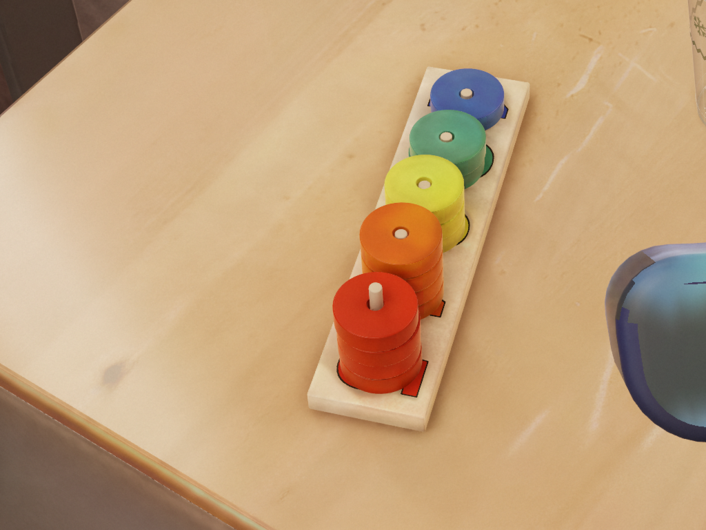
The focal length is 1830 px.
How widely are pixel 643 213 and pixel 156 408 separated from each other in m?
0.252

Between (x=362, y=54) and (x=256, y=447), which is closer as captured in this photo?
(x=256, y=447)

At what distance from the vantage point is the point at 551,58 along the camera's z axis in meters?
0.954

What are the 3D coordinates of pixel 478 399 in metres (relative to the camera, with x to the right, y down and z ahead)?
(0.056, 0.060, 0.816)

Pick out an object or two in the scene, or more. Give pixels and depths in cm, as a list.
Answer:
- orange disc [421,251]: 80.4 cm
- wooden peg board [389,411]: 80.1 cm
- red disc [355,292]: 79.1 cm

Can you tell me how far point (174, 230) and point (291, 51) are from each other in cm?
13.5

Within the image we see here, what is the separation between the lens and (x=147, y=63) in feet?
3.174

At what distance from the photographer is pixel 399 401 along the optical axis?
2.637 ft

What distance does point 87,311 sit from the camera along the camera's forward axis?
0.861 metres

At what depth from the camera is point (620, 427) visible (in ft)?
2.634

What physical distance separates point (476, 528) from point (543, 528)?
2.8cm

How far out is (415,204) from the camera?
32.35 inches

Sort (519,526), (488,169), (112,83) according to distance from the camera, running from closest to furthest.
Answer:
(519,526) → (488,169) → (112,83)

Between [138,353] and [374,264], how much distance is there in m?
0.121

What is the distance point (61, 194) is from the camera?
910 mm

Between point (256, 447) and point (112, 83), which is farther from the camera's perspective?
point (112, 83)

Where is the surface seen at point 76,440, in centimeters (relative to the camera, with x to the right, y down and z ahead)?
(-12.7, 8.1, 84.3)

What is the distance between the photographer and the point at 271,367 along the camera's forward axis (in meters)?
0.834
